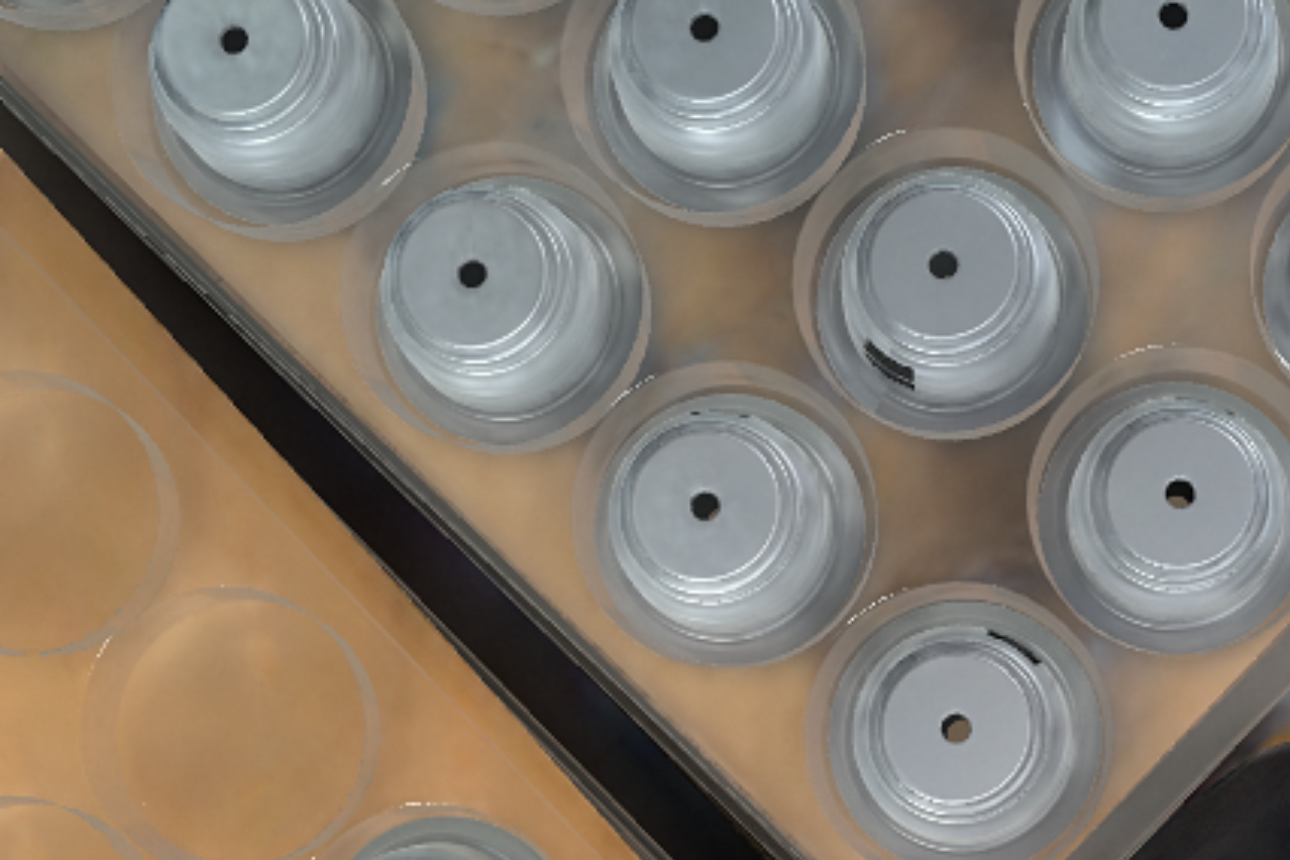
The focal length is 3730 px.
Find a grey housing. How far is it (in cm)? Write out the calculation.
Location: (752, 588)
Edge pixels: (609, 469), (850, 590)
Apparent size = sqrt((850 - 609)**2 + (590 - 469)**2) = 270 px
Actual size ~ 9.1 cm
Distance from the camera = focal length * actual size / apparent size = 3730 * 9.1 / 270 = 125.7 cm
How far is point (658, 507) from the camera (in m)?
1.179
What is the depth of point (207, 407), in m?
1.353
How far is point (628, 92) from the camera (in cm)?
120.5
